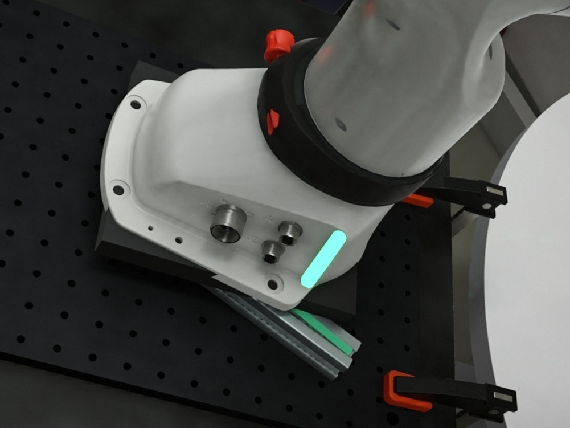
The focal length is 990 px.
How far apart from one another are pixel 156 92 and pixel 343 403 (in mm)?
283

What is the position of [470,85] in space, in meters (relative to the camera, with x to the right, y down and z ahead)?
(0.107, -0.074, 0.574)

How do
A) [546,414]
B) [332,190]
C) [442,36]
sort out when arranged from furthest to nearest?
1. [546,414]
2. [332,190]
3. [442,36]

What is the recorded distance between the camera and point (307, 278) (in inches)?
29.13

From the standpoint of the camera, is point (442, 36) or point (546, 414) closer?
point (442, 36)

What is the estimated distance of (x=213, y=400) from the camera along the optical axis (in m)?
0.724

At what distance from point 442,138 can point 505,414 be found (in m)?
0.389

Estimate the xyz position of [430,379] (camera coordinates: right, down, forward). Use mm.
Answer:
(115, 132, 788)

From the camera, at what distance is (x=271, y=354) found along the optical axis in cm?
76.5

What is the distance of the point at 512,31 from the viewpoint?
2.162 metres

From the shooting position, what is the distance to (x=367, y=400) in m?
0.783

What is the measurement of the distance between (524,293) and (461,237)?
3.241 ft

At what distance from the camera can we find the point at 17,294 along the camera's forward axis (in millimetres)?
698

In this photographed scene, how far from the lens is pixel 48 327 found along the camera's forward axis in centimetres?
69.6

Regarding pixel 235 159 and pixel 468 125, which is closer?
pixel 468 125

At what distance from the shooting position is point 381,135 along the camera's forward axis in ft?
2.043

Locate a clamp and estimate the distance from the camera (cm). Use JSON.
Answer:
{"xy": [438, 391], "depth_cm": 78.3}

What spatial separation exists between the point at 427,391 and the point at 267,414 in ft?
0.438
